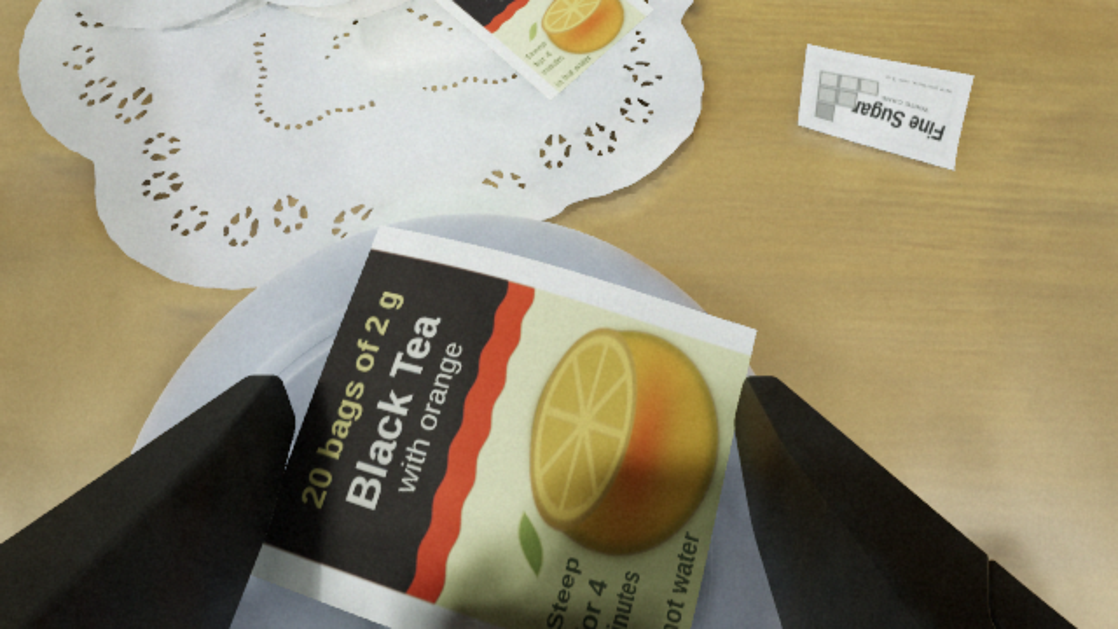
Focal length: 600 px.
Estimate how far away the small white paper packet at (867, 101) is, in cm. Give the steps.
Actual size ≈ 5.6 cm
Opposite edges: (802, 88), (962, 122)
Apparent size = √((962 − 802)² + (122 − 88)²) = 164 px
Depth = focal length × actual size / apparent size = 600 × 5.6 / 164 = 20.5 cm
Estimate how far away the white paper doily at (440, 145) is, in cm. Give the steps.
Actual size ≈ 20.8 cm
Opposite edges: (62, 145), (679, 145)
Apparent size = 679 − 62 = 617 px
Depth = focal length × actual size / apparent size = 600 × 20.8 / 617 = 20.2 cm
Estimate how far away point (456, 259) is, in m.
0.098
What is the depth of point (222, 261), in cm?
19.0
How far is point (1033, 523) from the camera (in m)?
0.173
